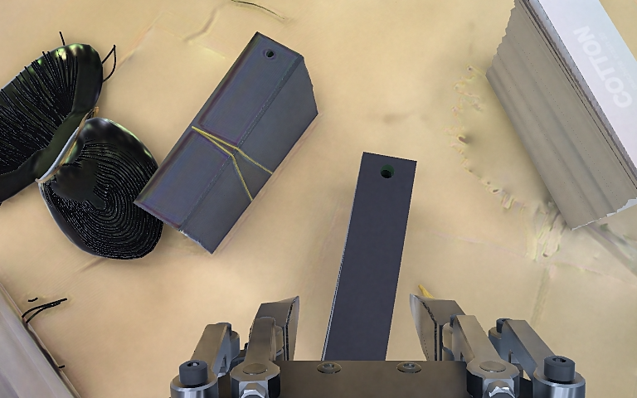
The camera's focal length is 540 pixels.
> Pixel x=503, y=356 vs the white tag located at x=561, y=46: is the first one farther from the camera?
No.
> What is the distance between pixel x=614, y=349 and pixel x=608, y=208, measured point to point?
9.9 centimetres.
> What's the camera depth reading for pixel x=408, y=226?
37.3 centimetres.
> Estimate the camera's range to pixel x=310, y=170.
38.7 centimetres.
> In three-dimensional space, how far apart are the white tag located at x=561, y=46 and pixel x=540, y=241?
13.7 centimetres.
> Which one's nearer, pixel x=608, y=208 or pixel x=540, y=241?
Pixel x=608, y=208.
> Give me the direct distance from pixel x=310, y=170 to pixel x=408, y=226.
7.9 centimetres.
